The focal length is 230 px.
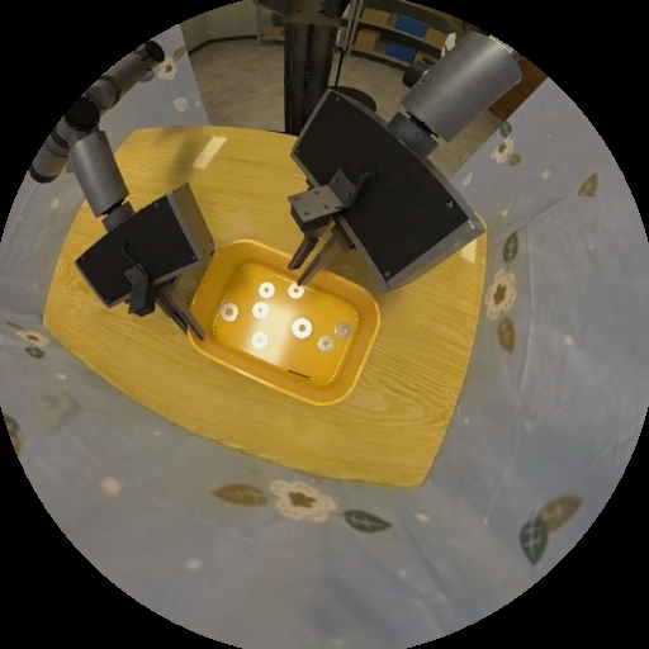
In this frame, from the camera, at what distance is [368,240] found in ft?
0.494

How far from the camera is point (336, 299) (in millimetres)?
350

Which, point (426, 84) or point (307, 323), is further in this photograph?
point (307, 323)

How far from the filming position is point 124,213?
14.2 cm

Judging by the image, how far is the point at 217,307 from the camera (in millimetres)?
328

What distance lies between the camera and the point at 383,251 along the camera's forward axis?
0.475 ft

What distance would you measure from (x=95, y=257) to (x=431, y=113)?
31.2cm

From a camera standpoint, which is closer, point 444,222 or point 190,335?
point 444,222

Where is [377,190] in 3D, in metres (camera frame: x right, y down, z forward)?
(0.034, -0.087, 0.130)

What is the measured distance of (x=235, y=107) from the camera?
113.2 centimetres

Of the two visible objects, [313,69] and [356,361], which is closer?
[356,361]

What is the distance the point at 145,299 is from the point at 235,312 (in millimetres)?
162

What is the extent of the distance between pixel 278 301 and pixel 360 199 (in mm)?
226

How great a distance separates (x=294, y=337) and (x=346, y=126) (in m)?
0.279

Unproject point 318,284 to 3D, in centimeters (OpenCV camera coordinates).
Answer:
(-0.8, -5.8, 33.2)

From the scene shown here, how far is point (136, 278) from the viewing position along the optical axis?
0.179 metres

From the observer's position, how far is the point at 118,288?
0.595 feet
